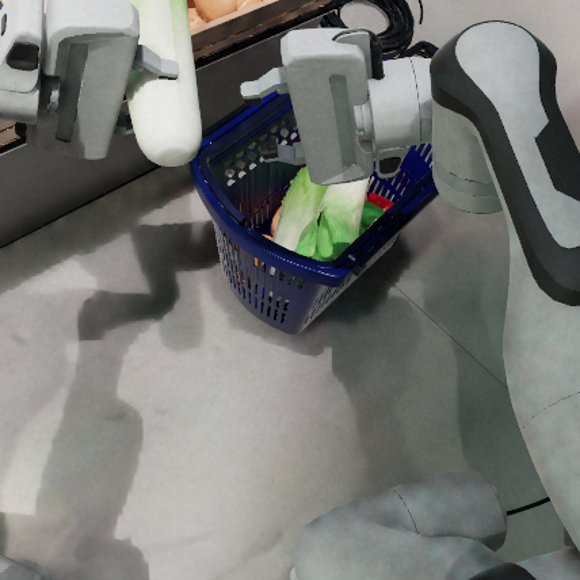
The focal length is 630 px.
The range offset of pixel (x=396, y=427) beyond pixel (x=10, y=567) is 496 mm.
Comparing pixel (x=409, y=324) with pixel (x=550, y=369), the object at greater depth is pixel (x=409, y=324).
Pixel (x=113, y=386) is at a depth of 1149 mm.
